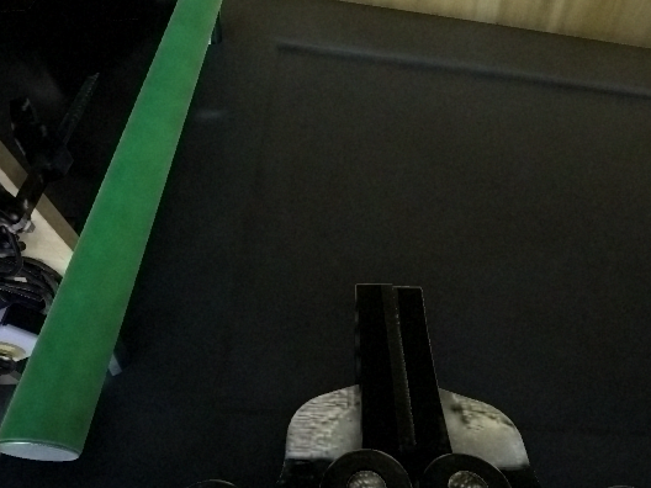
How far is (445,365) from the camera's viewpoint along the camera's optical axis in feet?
0.441

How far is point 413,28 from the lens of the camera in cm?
24.1

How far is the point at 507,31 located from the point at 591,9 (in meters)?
0.048

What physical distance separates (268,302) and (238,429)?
36 millimetres

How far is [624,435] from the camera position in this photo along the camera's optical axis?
0.416 ft

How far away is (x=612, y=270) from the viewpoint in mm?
162

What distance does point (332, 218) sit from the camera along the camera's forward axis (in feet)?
0.529

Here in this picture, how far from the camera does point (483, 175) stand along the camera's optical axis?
0.183 meters

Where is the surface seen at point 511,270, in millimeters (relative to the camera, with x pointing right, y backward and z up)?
(61, -157, -9)

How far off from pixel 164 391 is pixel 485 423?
8.1cm

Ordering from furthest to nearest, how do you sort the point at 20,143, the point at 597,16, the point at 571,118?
the point at 20,143, the point at 597,16, the point at 571,118

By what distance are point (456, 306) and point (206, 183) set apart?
0.298 ft

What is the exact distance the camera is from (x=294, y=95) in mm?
198

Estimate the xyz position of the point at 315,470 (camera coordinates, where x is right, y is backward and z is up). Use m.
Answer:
(-0.001, -0.068, -0.032)

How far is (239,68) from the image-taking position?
203mm

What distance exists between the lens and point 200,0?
0.569ft

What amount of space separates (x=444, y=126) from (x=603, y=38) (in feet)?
0.472

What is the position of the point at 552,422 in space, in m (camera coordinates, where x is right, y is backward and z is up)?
(0.062, -0.128, -0.048)

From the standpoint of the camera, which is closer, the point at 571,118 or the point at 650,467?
the point at 650,467

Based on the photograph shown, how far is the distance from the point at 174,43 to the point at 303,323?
0.097 meters

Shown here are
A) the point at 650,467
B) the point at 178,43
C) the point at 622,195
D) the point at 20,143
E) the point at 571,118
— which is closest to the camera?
the point at 650,467

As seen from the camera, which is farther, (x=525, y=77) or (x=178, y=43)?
(x=525, y=77)

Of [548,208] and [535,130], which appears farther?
[535,130]
